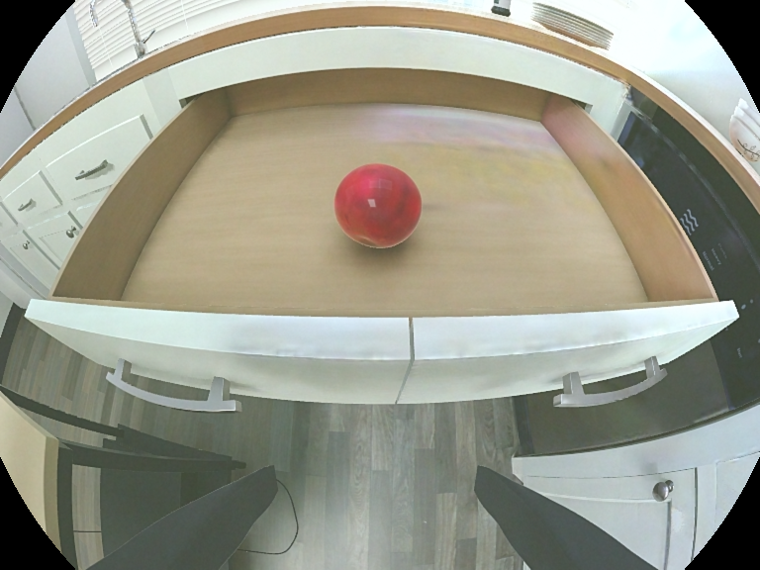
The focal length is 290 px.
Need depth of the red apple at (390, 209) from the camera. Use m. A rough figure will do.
0.22 m from the camera.
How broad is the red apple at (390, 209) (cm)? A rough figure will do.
About 7 cm across.
